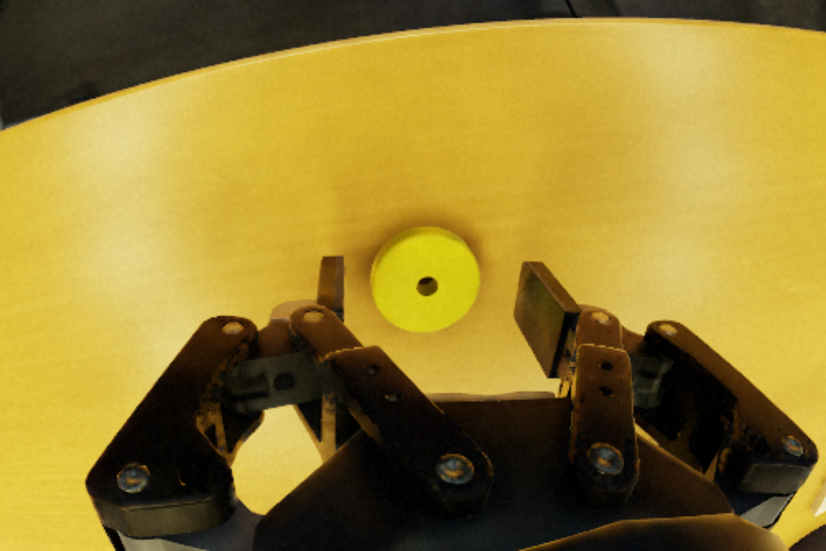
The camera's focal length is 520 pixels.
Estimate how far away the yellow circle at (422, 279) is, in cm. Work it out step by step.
Physical span ≈ 3.8 cm
Edges: (370, 279), (480, 279)
Span in pixels = 480 - 370 = 110 px
Distance = focal length × physical span / span in pixels = 520 × 3.8 / 110 = 18.0 cm
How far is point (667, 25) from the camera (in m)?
0.14
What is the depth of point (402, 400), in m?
0.09
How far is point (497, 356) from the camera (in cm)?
20.0
